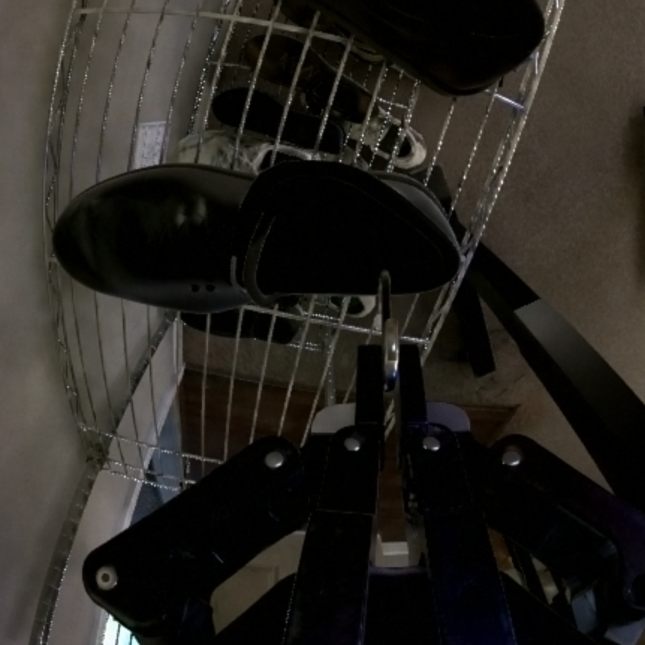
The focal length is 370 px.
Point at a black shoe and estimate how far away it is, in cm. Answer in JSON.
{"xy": [328, 240], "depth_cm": 26.1}
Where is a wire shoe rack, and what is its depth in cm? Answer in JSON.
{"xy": [59, 555], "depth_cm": 24.2}
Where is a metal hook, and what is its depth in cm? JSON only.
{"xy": [391, 338], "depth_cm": 10.3}
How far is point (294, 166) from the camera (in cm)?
19.7
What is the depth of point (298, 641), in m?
0.04
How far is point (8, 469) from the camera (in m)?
0.22
